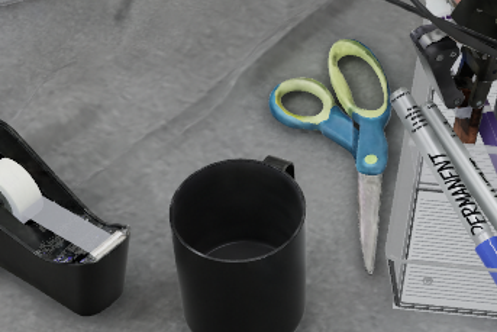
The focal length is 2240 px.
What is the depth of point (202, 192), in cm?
139.6
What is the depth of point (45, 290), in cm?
144.5
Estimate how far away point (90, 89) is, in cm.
156.7
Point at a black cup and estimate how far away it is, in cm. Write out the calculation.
Location: (251, 250)
Opposite edges: (175, 255), (305, 255)
Apparent span = 305 - 175 = 130 px
True span ≈ 7.9 cm
Depth = focal length · true span / apparent span = 2240 · 7.9 / 130 = 136.1 cm
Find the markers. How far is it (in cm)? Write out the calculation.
Location: (402, 105)
Opposite edges: (396, 89), (484, 240)
Apparent span = √((484 - 396)² + (240 - 89)²) = 175 px
True span ≈ 11.7 cm
Depth = focal length · true span / apparent span = 2240 · 11.7 / 175 = 149.8 cm
